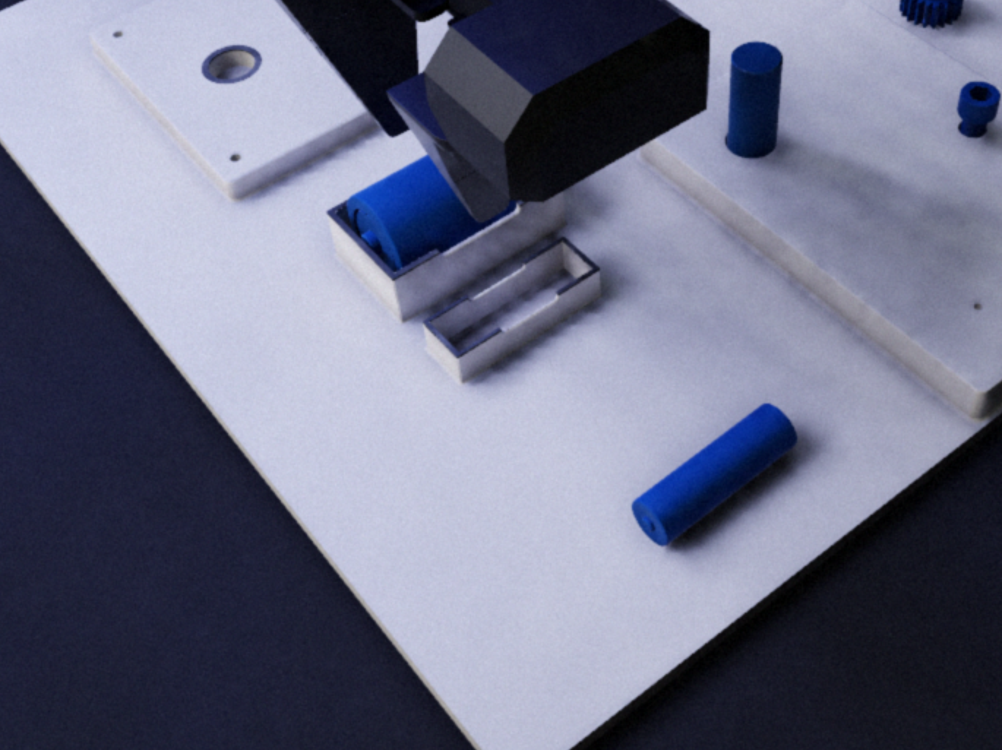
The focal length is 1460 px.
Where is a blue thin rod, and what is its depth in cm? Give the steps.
Position in the image: (774, 433)
Edge pixels: (641, 529), (788, 419)
Size in the image = sqrt((788 - 641)^2 + (529 - 419)^2) = 184 px
Actual size: about 5.1 cm
Depth = focal length * actual size / size in the image = 1460 * 5.1 / 184 = 40.5 cm
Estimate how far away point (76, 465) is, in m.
0.434
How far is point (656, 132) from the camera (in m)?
0.353
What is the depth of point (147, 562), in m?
0.410
